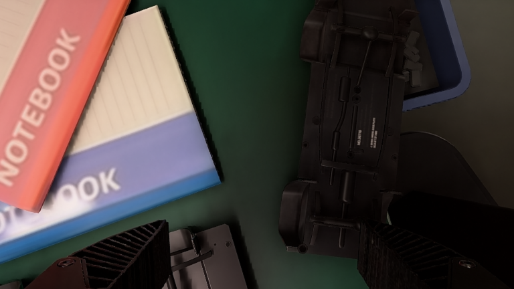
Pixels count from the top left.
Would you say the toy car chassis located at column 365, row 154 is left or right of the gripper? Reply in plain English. Easy: right.
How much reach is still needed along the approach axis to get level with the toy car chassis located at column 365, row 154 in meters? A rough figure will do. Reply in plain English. 0.06 m from the fingertips.
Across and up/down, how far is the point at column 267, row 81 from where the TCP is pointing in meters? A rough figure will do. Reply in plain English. You'd go 0.00 m right and 0.09 m up.
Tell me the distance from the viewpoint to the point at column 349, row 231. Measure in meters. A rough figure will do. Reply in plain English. That's 0.22 m.
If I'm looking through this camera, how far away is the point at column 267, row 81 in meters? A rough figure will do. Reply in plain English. Maybe 0.25 m.
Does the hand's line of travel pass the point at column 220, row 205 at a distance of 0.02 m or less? no
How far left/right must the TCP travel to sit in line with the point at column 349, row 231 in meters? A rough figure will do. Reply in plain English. From here, 0.06 m right.
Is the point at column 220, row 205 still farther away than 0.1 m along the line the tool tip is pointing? no
